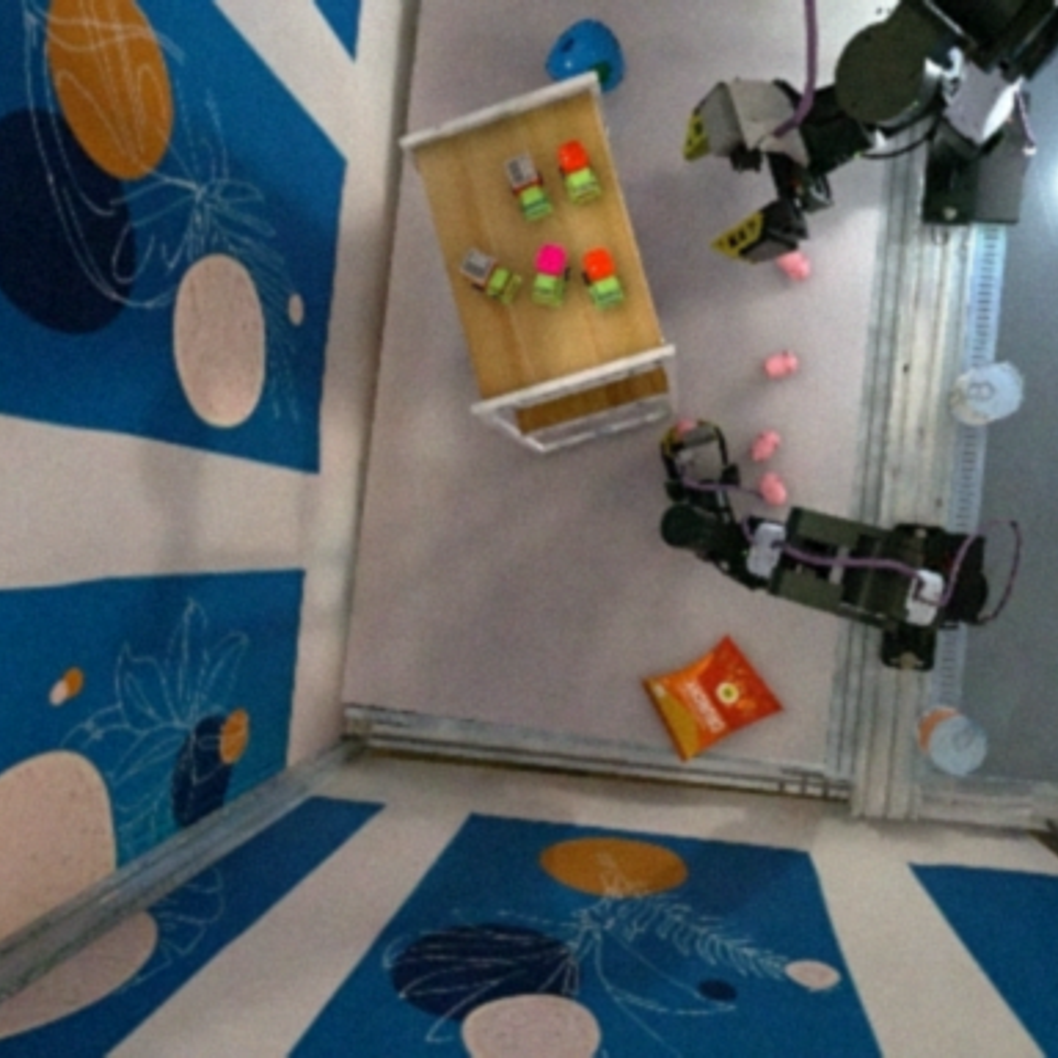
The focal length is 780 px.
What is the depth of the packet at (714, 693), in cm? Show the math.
Real size ≈ 15.3 cm
Edge pixels: (661, 721), (757, 672)
Apparent size = √((757 - 661)² + (721 - 672)²) = 108 px
Depth = focal length · real size / apparent size = 780 · 15.3 / 108 = 110.5 cm
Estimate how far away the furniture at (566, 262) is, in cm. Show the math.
Real size ≈ 19.6 cm
Edge pixels: (452, 294), (635, 243)
Apparent size = √((635 - 452)² + (294 - 243)²) = 190 px
Depth = focal length · real size / apparent size = 780 · 19.6 / 190 = 80.5 cm
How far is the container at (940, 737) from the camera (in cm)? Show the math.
Real size ≈ 7.0 cm
Edge pixels: (931, 758), (969, 720)
Apparent size = √((969 - 931)² + (758 - 720)²) = 54 px
Depth = focal length · real size / apparent size = 780 · 7.0 / 54 = 101.1 cm
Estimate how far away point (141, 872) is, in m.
0.734
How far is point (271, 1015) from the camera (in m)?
0.582
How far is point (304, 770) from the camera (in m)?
1.049
